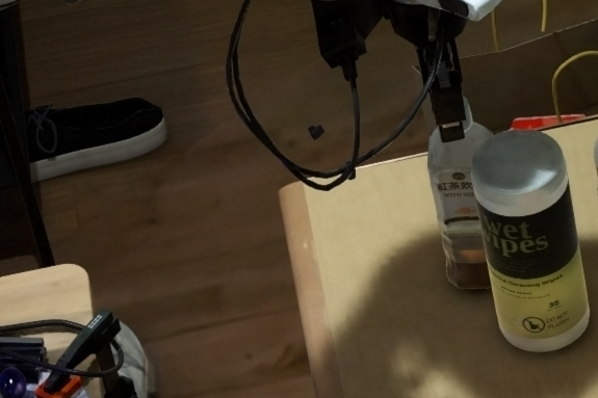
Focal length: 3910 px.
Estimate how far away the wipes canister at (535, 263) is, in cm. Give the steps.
True size: about 8.5 cm
Opposite edges: (488, 271), (581, 256)
Size in the image = sqrt((581 - 488)^2 + (271 - 256)^2) = 94 px
Distance from the camera = focal length * true size / size in the image = 3910 * 8.5 / 94 = 353.6 cm
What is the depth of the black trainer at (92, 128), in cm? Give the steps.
True size: about 7.8 cm
Opposite edges: (87, 104), (101, 165)
Size in the image = sqrt((101 - 87)^2 + (165 - 104)^2) = 63 px
Distance from the camera = focal length * true size / size in the image = 3910 * 7.8 / 63 = 484.1 cm
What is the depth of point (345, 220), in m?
3.743
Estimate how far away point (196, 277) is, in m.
4.773
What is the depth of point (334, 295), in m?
3.673
